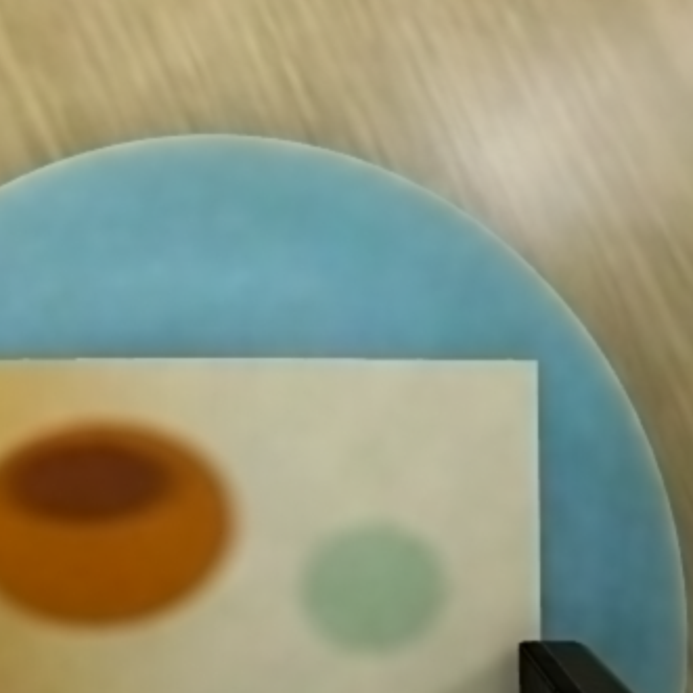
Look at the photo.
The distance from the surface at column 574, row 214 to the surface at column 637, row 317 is 26 mm.
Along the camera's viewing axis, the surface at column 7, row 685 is 62 mm out.
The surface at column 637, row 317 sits 175 mm from the camera.
